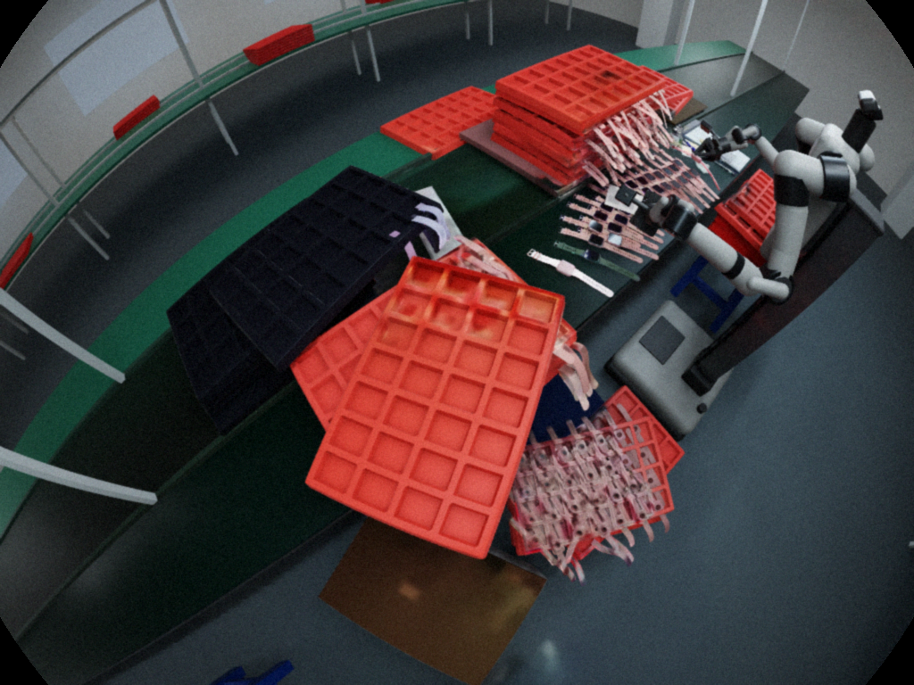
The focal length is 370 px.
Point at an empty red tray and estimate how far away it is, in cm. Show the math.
Pixel: (457, 379)
Endpoints: (355, 367), (530, 431)
Apparent size = √((530 - 355)² + (431 - 367)²) = 186 px
Actual size ≈ 33.0 cm
Depth = focal length × actual size / apparent size = 370 × 33.0 / 186 = 65.6 cm
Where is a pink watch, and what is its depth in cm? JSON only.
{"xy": [563, 268], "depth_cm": 89.7}
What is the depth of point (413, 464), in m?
0.578
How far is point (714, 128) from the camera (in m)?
1.276
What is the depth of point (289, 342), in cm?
66.0
